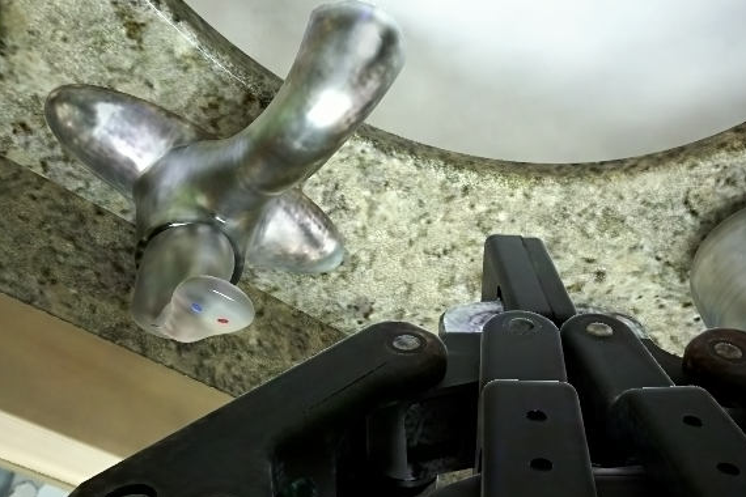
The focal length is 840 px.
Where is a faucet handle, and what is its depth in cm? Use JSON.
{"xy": [161, 305], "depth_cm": 32.8}
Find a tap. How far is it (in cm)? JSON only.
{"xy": [274, 212], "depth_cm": 41.3}
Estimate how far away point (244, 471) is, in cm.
9.5
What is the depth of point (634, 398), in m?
0.105
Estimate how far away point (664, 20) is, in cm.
48.6
